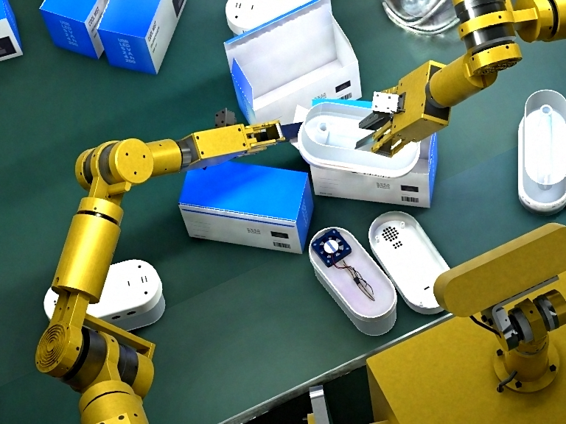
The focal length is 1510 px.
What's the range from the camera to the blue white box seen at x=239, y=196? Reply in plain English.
In camera coordinates, the blue white box seen at x=239, y=196 has a depth of 232 cm.
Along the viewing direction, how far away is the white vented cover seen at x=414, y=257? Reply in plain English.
The distance from the camera to the white vented cover seen at x=414, y=257 is 236 cm.
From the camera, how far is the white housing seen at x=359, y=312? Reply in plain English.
The picture puts the white housing seen at x=359, y=312 at a depth of 227 cm.
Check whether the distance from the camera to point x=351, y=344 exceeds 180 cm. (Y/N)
Y.
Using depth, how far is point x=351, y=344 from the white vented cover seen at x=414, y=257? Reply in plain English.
Going straight from point x=351, y=344 to the white vented cover seen at x=414, y=257 covers 18 cm.
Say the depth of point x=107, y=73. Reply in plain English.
The picture puts point x=107, y=73 at a depth of 259 cm.
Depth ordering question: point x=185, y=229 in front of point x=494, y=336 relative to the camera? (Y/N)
N.
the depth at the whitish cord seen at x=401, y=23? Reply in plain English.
The depth of the whitish cord seen at x=401, y=23 is 256 cm.
